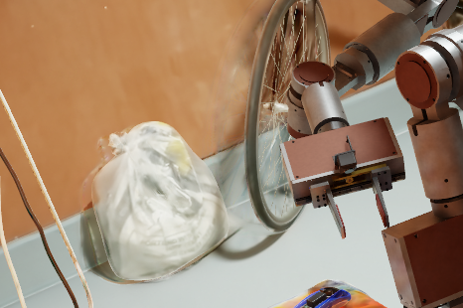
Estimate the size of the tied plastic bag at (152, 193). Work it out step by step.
Physical size ~ 36.4 cm
Opposite edges: (131, 129), (178, 269)
Apparent size = sqrt((178 - 131)**2 + (269 - 129)**2) = 148 px
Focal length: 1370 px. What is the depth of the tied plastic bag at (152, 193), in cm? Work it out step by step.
Depth = focal length * physical size / apparent size = 1370 * 36.4 / 148 = 336.9 cm
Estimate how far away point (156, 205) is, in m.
3.356
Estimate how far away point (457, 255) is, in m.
1.379
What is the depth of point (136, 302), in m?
3.336
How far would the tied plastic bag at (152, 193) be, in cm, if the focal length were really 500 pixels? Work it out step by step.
Depth = focal length * physical size / apparent size = 500 * 36.4 / 148 = 123.0 cm
